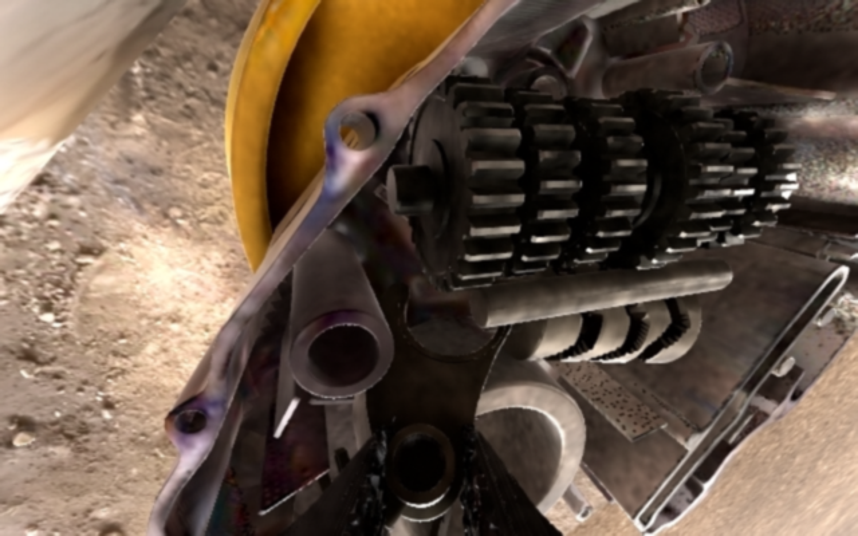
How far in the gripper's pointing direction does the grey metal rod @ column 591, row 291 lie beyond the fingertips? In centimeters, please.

approx. 1.8cm

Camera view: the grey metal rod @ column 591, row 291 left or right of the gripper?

right

